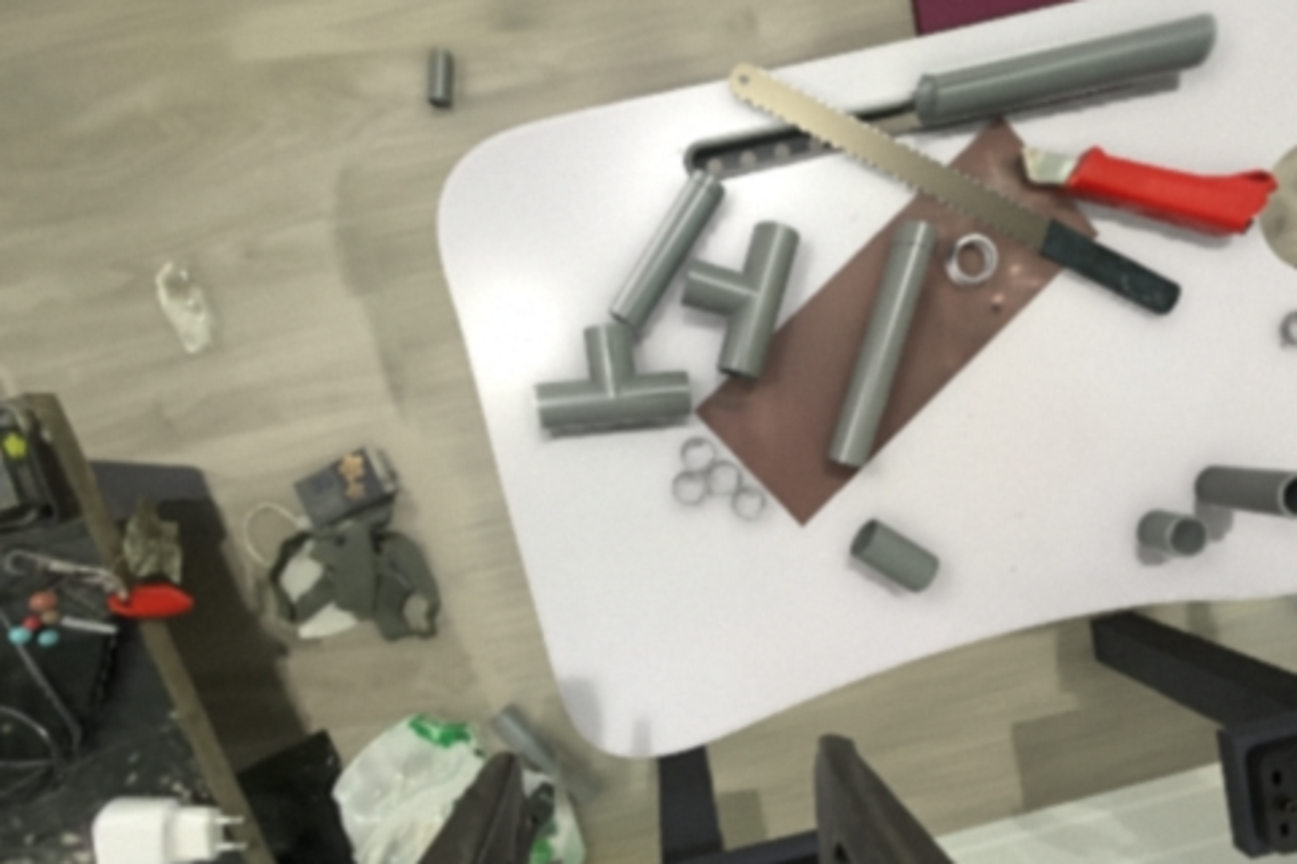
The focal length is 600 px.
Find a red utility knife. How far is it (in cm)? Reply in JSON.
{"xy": [1223, 200], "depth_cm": 34.1}
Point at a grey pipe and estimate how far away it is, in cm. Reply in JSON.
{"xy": [671, 248], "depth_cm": 32.5}
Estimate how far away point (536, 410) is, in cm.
32.5
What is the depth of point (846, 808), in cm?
8.1
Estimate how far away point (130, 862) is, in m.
0.36
